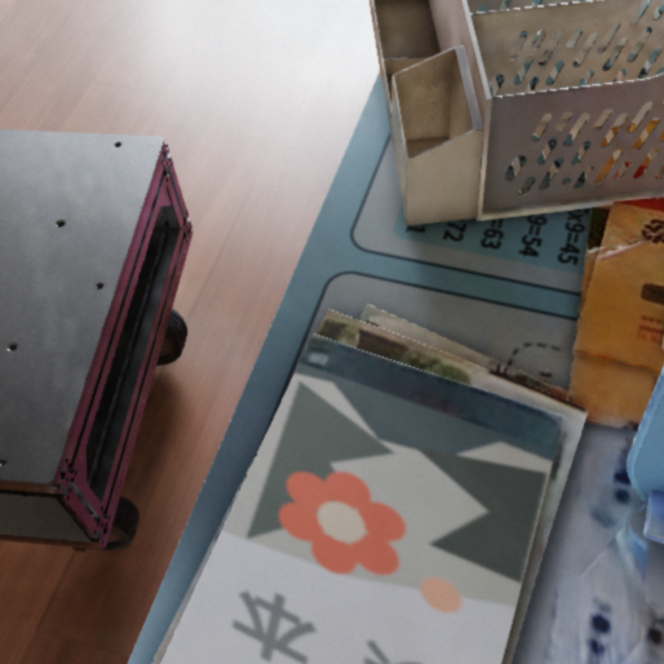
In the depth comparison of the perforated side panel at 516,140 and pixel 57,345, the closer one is the perforated side panel at 516,140.
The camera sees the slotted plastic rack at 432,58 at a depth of 22.6 in.
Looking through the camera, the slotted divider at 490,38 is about 22.2 in away.
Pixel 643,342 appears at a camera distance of 20.1 in.
